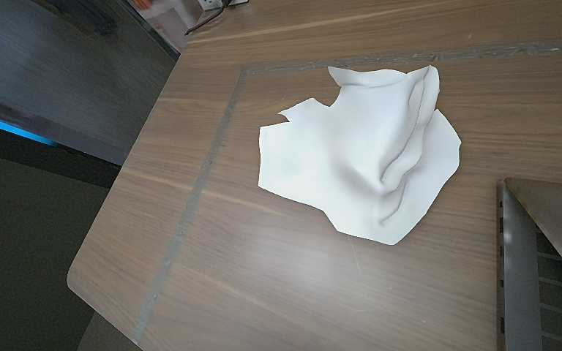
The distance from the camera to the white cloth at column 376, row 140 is 17 cm.
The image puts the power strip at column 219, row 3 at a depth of 46 cm.
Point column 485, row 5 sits 25 cm from the camera.
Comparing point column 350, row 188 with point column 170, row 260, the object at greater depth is point column 170, row 260.
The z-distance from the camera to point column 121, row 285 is 29 cm.
